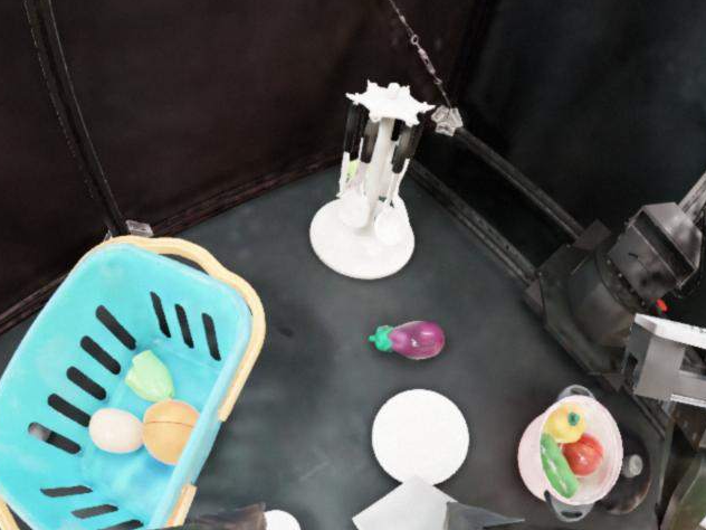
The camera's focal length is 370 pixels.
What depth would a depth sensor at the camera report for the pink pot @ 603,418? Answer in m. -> 0.320 m
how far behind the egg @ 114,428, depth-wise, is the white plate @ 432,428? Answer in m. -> 0.082 m
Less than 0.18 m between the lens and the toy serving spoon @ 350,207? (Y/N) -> N
